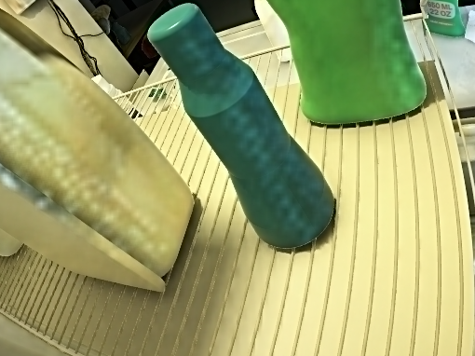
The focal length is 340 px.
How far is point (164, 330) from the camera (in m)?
0.212
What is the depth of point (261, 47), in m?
0.898
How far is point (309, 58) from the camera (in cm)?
20.9
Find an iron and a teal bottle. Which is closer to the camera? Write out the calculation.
Iron: at (98, 180), depth ≈ 18.4 cm
Teal bottle: at (243, 145), depth ≈ 15.2 cm
Comparison: 15.2 < 18.4
Closer: teal bottle
